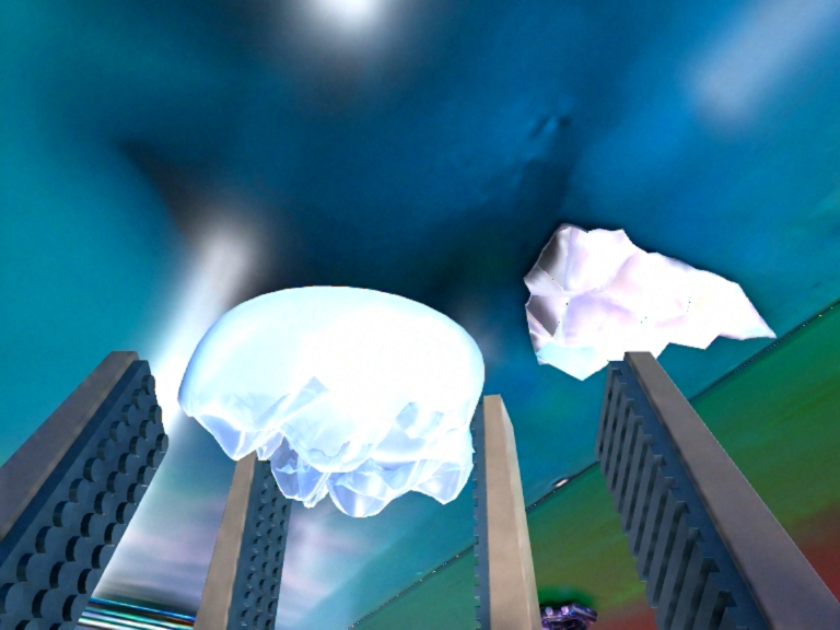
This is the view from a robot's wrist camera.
<question>In the wrist-mounted camera's picture, how far above or below the tool's aim does the surface at (349, 27) appear? Roughly is fine.</question>
<answer>up: 0.05m</answer>
<question>In the wrist-mounted camera's picture, how far above or below the tool's aim does the surface at (730, 112) appear? Roughly is fine.</question>
<answer>up: 0.03m</answer>
<question>What's the lateral misalignment of the surface at (708, 273) relative to the jaws? Roughly is fine.</question>
<answer>right: 0.10m</answer>
<question>Estimate how far the surface at (349, 27) sits to the left or right of the gripper tips. Roughly is fine.</question>
<answer>left: 0.01m</answer>
<question>How far forward, along the gripper's axis, is the surface at (708, 273) from the tips of the jaws? Roughly is fine.</question>
<answer>0.09m</answer>
<question>Ignoring left-right and up-down, how far ahead of the fingers along the approach axis is the surface at (349, 27)? Roughly is fine.</question>
<answer>0.07m</answer>
